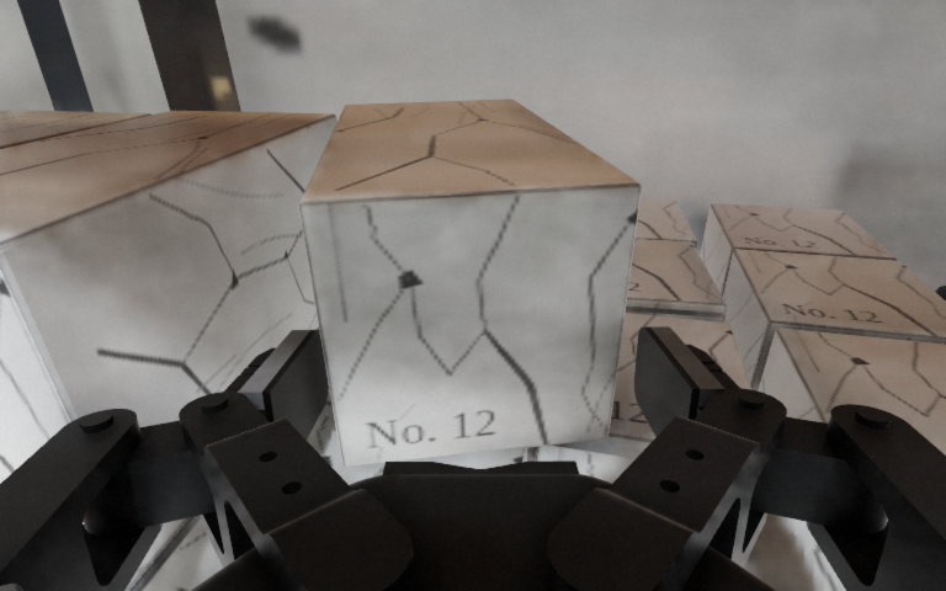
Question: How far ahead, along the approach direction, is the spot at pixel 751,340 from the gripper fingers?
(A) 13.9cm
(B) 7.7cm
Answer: B

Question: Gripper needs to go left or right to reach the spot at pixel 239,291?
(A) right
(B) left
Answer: B

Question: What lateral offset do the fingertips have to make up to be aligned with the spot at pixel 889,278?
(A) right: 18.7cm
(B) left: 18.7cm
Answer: A

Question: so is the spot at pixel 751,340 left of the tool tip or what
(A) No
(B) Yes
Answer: A

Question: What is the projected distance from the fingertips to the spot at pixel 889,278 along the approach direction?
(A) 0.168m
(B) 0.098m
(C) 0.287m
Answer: B

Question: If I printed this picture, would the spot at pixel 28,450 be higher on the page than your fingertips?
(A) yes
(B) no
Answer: B

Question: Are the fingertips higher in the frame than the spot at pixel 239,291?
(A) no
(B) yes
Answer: A

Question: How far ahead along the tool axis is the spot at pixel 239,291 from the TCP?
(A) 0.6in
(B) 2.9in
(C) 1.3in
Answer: A

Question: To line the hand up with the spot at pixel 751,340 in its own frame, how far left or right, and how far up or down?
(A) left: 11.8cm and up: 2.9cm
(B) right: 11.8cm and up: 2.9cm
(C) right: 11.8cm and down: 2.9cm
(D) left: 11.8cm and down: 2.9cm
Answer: C

